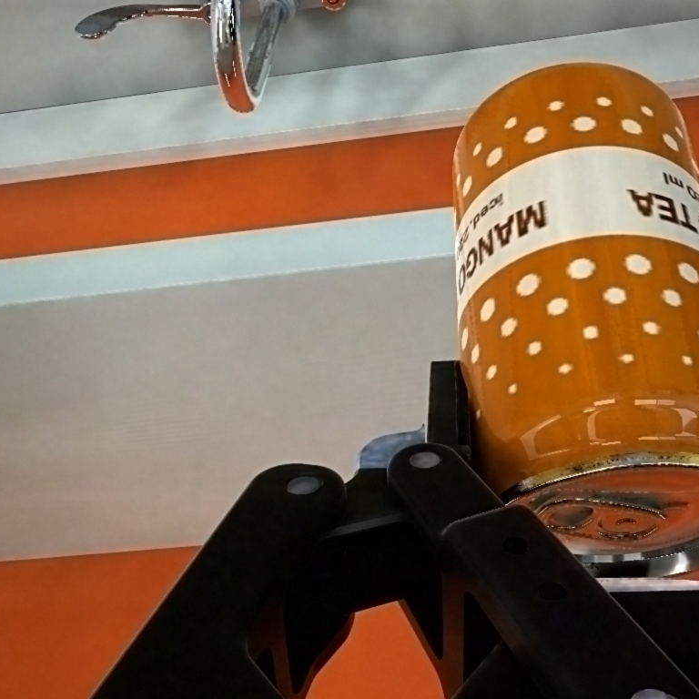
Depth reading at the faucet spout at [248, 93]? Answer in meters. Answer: 0.537 m
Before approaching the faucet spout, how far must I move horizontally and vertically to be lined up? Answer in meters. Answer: 0.159 m to the left, 0.022 m up
